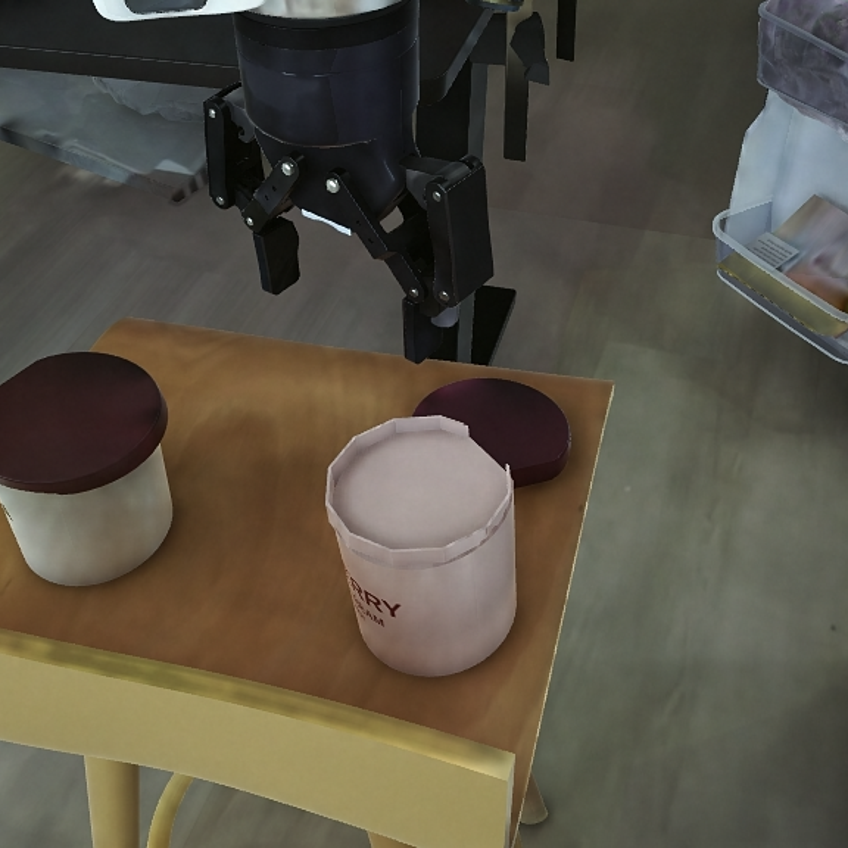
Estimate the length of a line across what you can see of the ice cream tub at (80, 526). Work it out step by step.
True size: about 8.8 cm
Edge pixels: (14, 536), (171, 505)
Size in pixels = sqrt((171 - 14)^2 + (536 - 505)^2) = 160 px
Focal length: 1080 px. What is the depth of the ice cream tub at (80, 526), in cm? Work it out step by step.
Depth = focal length * true size / size in pixels = 1080 * 8.8 / 160 = 59.4 cm
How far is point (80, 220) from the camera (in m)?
2.02
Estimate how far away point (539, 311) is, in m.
1.73
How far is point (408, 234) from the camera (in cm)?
47.3
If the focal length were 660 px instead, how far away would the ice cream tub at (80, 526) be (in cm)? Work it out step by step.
Depth = focal length * true size / size in pixels = 660 * 8.8 / 160 = 36.3 cm
